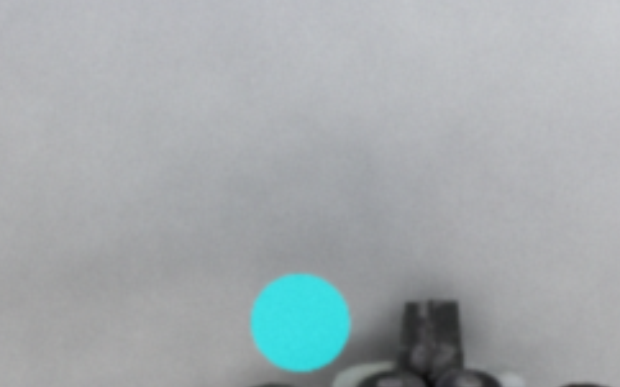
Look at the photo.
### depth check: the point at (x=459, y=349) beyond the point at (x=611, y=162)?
No

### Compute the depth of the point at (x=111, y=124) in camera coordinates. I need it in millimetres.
Measured from the camera, the point at (x=111, y=124) is 172 mm away.

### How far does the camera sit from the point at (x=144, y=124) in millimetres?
In camera coordinates, the point at (x=144, y=124) has a depth of 171 mm.

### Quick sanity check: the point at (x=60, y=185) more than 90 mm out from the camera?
Yes

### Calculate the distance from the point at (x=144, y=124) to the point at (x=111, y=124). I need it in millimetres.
The 3D distance between the point at (x=144, y=124) and the point at (x=111, y=124) comes to 8 mm.

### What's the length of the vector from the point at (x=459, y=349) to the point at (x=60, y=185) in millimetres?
The actual distance between the point at (x=459, y=349) and the point at (x=60, y=185) is close to 102 mm.

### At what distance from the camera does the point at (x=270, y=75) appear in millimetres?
From the lens, the point at (x=270, y=75) is about 165 mm away.

